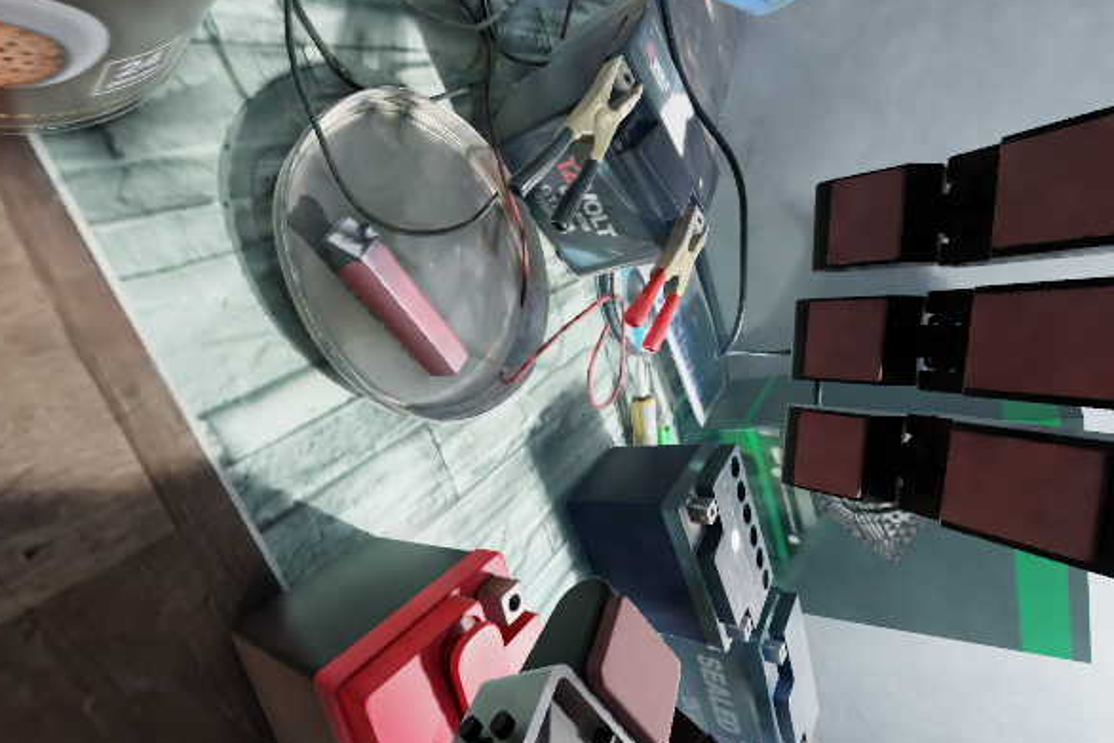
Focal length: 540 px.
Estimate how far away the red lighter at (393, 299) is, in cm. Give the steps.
True size ≈ 8.3 cm
Endpoints: (336, 224), (452, 376)
Size in the image = √((452 − 336)² + (376 − 224)²) = 191 px
Distance = focal length × true size ÷ size in the image = 540 × 8.3 ÷ 191 = 23.5 cm
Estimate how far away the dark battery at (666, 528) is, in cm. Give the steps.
True size ≈ 13.0 cm
Endpoints: (644, 445), (697, 641)
Size in the image = √((697 − 644)² + (641 − 445)²) = 203 px
Distance = focal length × true size ÷ size in the image = 540 × 13.0 ÷ 203 = 34.6 cm
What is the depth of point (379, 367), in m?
0.247
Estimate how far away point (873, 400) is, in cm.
40.9
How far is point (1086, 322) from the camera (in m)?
0.115
